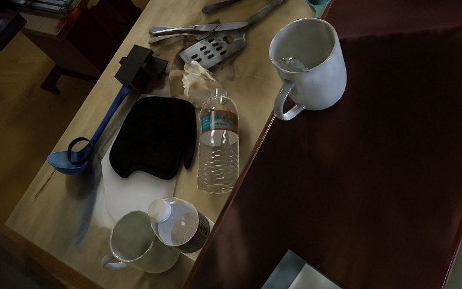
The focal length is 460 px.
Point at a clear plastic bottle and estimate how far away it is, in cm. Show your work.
Pixel: (215, 132)
Endpoints: (218, 88), (218, 193)
Span in pixels = 193 - 88 = 105 px
True span ≈ 19.5 cm
Distance = focal length × true span / span in pixels = 460 × 19.5 / 105 = 85.4 cm
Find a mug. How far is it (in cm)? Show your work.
Pixel: (315, 52)
Endpoints: (304, 18), (311, 110)
Span in pixels = √((311 - 304)² + (110 - 18)²) = 92 px
True span ≈ 11.3 cm
Distance = focal length × true span / span in pixels = 460 × 11.3 / 92 = 56.5 cm
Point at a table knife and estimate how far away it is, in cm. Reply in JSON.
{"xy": [156, 31], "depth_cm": 103.7}
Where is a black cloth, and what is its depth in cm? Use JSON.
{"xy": [145, 139], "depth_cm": 90.1}
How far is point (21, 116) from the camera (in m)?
2.509
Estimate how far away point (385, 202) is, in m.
0.524
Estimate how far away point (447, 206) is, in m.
0.498
